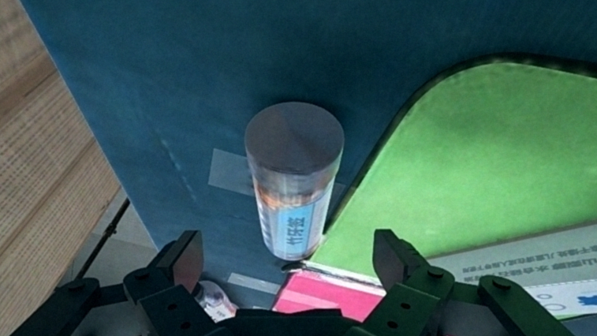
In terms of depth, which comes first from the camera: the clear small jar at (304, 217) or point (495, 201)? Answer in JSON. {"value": "clear small jar at (304, 217)"}
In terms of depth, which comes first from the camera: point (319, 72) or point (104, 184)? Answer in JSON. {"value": "point (319, 72)"}
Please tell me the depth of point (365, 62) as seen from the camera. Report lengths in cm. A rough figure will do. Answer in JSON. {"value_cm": 15}
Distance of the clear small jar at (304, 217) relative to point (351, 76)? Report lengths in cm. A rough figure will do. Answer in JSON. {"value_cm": 8}
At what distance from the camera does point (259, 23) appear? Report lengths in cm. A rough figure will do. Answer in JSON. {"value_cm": 15}
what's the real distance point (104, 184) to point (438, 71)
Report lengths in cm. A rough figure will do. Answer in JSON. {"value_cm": 147}
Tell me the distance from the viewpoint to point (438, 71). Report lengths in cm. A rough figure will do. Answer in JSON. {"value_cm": 15}
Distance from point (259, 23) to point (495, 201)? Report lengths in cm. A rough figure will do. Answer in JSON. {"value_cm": 19}
